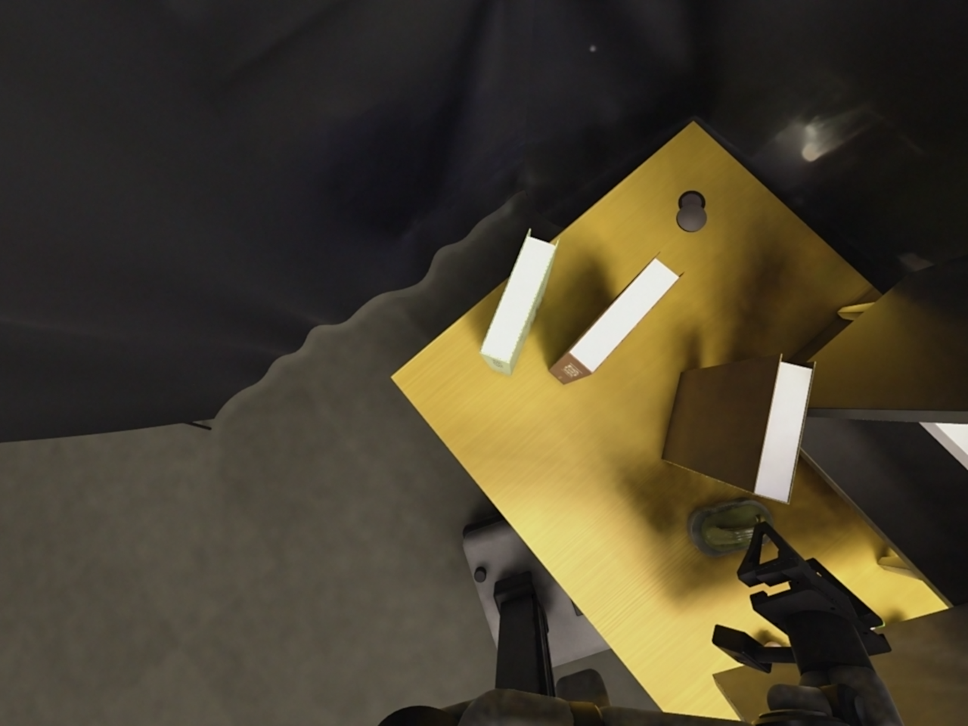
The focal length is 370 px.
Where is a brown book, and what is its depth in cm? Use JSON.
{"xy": [734, 412], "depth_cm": 50.1}
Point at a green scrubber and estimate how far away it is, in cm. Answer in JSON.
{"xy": [705, 526], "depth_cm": 64.8}
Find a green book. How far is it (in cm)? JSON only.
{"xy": [538, 257], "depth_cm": 47.3}
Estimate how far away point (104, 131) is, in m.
0.55
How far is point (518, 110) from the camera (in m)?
1.06
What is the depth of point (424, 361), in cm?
74.5
